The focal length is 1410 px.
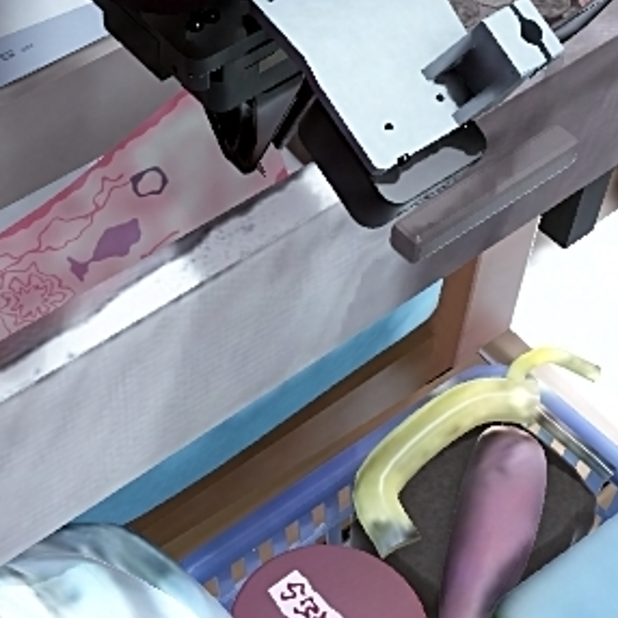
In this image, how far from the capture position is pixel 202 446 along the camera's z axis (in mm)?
664

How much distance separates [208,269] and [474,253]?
0.552 feet

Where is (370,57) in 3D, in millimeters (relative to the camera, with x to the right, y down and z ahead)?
(18, -73, 410)

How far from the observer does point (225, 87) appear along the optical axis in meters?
0.428

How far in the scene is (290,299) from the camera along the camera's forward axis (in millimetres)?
516

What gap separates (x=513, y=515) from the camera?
70.1cm

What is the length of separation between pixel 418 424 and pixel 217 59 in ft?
1.138

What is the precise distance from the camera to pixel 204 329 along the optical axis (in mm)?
488

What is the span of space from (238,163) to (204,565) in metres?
0.244

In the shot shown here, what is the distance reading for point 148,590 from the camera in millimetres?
566

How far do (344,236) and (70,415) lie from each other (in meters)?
0.120

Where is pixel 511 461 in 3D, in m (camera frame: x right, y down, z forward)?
(0.101, 0.076, 0.718)

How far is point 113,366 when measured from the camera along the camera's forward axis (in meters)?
0.463

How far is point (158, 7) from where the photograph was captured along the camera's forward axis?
0.345 metres

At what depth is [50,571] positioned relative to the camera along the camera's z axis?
0.556 m

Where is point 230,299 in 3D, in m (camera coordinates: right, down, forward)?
(-0.027, -0.003, 0.486)
